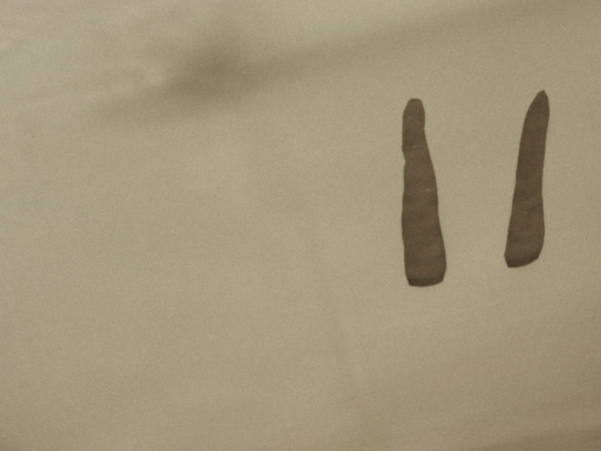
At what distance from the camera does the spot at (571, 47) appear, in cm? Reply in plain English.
It's 54.4 centimeters away.
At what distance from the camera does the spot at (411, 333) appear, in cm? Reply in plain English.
It's 82.7 centimeters away.
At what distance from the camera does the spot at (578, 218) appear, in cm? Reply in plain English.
It's 70.2 centimeters away.
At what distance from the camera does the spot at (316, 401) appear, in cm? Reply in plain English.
It's 92.6 centimeters away.
